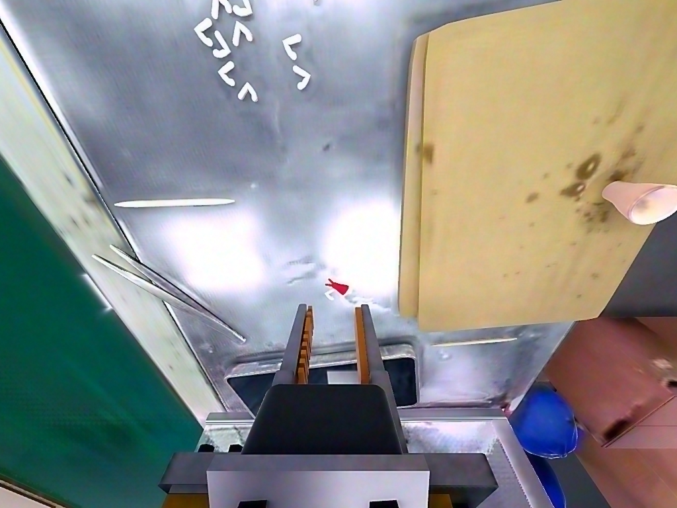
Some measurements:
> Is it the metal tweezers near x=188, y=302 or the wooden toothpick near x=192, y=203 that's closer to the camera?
the wooden toothpick
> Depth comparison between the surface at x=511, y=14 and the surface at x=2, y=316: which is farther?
the surface at x=2, y=316
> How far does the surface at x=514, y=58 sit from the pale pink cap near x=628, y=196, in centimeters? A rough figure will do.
approx. 7 centimeters
